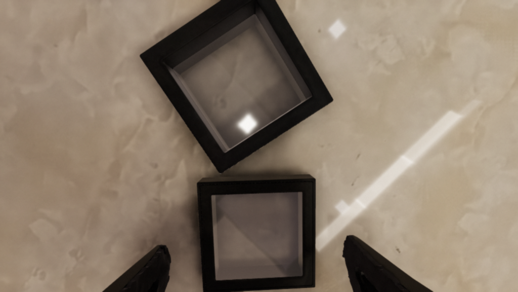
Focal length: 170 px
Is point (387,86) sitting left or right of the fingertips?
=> right
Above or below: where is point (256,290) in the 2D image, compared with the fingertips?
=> below
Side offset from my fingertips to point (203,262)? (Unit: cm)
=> 3.3cm to the left
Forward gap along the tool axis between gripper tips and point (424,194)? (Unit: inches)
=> roughly 1.1in
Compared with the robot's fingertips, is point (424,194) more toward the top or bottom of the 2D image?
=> top
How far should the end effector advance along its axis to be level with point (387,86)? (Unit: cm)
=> roughly 5.2cm
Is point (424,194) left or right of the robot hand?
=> right
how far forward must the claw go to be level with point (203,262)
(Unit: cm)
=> roughly 0.6cm
